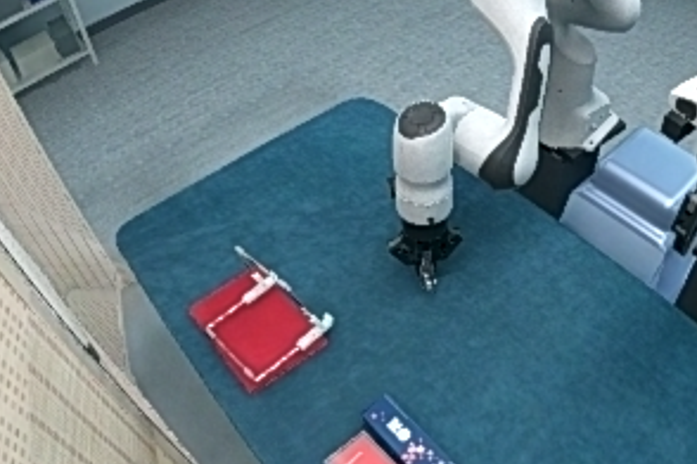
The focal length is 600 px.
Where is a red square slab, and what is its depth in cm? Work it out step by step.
Location: (273, 313)
Endpoints: (220, 354), (291, 301)
Apparent size = √((291 - 220)² + (354 - 301)²) = 89 px
Actual size ≈ 15.7 cm
Distance from the camera = focal length × actual size / apparent size = 600 × 15.7 / 89 = 105.8 cm
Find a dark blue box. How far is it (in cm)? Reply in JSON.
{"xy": [432, 458], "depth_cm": 79.8}
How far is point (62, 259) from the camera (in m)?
1.587
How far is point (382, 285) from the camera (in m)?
1.073
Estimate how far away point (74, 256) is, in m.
1.706
